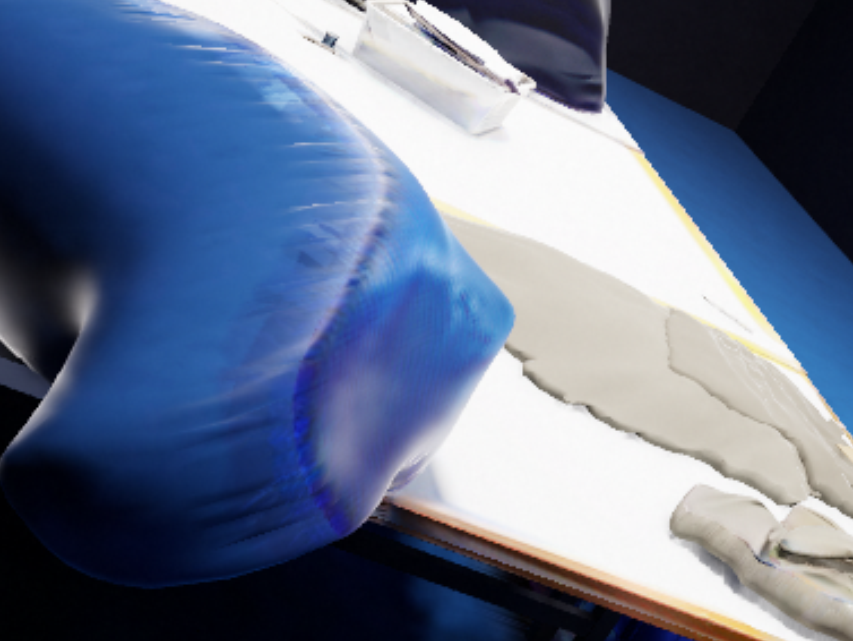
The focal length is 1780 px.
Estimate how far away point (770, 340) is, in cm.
346.6
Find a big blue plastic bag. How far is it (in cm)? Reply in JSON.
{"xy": [433, 322], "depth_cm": 187.1}
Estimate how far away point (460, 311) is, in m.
1.937
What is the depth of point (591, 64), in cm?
435.2
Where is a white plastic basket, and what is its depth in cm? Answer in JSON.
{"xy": [419, 73], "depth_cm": 367.9}
